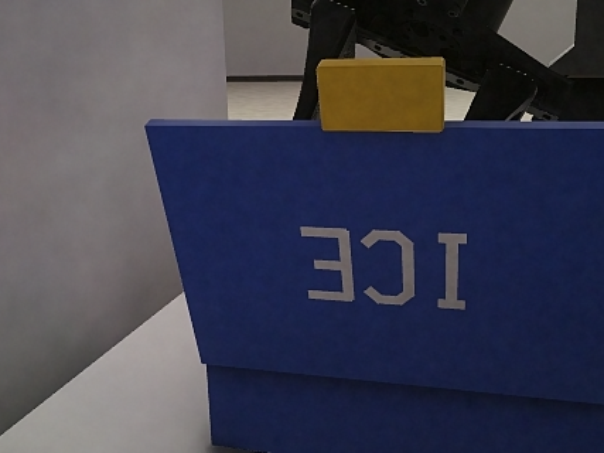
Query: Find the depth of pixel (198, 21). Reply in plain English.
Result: Approximately 62.7 cm.
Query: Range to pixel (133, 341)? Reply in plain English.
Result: I'd estimate 45.8 cm.
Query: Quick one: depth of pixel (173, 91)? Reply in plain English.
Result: Roughly 58.7 cm.
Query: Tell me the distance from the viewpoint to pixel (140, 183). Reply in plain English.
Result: The camera is 54.3 cm from pixel (140, 183).
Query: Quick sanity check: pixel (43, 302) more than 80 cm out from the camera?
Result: No.
